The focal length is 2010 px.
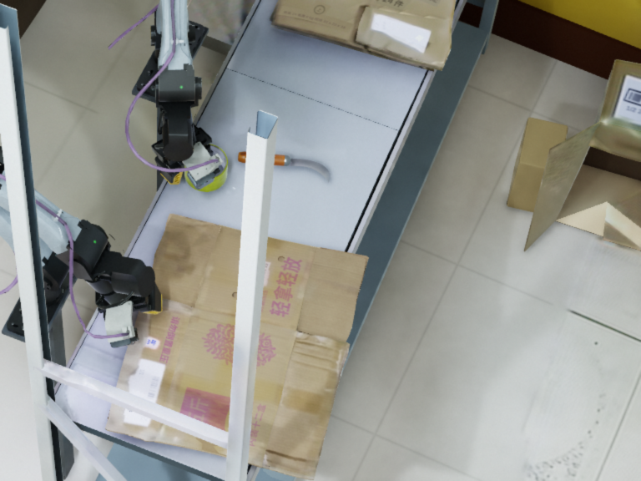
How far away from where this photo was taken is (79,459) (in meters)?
4.504

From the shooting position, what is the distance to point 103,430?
3.679m

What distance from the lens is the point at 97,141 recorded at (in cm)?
494.5

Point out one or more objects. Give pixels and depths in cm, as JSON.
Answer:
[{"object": "curved knife", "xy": [286, 161], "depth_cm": 398.7}]

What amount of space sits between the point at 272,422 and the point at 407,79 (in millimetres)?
844

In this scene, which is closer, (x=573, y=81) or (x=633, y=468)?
(x=633, y=468)

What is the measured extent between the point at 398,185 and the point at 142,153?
642 mm

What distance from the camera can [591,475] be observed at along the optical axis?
15.012ft

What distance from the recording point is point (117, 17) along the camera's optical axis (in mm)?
5144

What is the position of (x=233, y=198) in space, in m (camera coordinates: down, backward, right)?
(-0.083, -3.958, -0.172)

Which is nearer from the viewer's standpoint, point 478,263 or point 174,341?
point 174,341

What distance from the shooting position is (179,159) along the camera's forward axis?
3775mm

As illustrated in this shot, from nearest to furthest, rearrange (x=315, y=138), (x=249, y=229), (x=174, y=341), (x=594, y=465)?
(x=249, y=229) → (x=174, y=341) → (x=315, y=138) → (x=594, y=465)

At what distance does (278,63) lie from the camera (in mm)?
4135

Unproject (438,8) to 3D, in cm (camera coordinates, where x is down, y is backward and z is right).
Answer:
(-48.1, -416.2, 24.5)

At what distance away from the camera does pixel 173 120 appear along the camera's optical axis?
147.59 inches

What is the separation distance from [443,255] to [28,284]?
5.896 ft

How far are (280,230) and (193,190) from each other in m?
0.191
